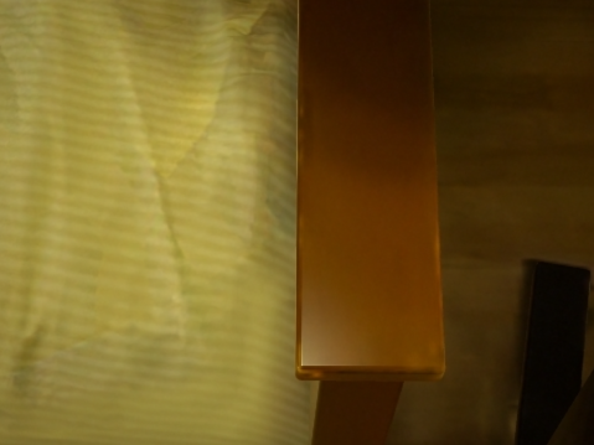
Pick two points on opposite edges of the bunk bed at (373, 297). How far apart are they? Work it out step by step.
Actual size ≈ 6.5 cm
Endpoints: (295, 296), (442, 299)
Size in pixels = √((442 − 295)² + (299 − 296)²) = 147 px
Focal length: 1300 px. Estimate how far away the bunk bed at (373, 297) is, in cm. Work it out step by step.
Depth = focal length × actual size ÷ size in pixels = 1300 × 6.5 ÷ 147 = 57.5 cm
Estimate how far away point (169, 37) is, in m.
0.73
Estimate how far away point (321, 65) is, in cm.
61.8
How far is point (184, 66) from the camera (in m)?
0.72
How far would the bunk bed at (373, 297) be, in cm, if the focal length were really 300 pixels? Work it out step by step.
Depth = focal length × actual size ÷ size in pixels = 300 × 6.5 ÷ 147 = 13.3 cm
